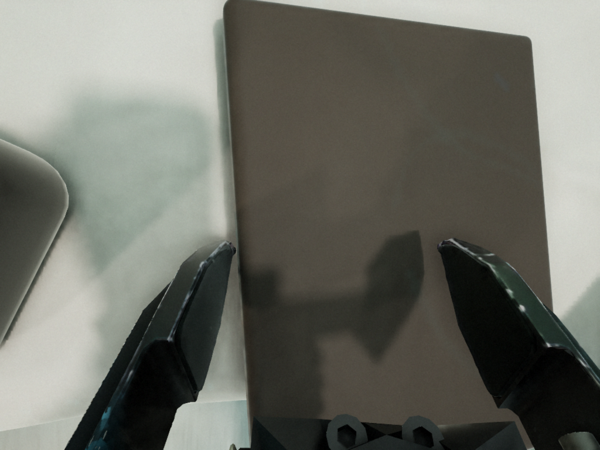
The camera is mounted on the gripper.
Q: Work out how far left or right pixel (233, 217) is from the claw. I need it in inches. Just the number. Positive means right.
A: -1.7
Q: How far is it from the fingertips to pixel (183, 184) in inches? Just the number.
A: 2.6
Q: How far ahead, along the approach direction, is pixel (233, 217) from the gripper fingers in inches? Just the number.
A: 0.5
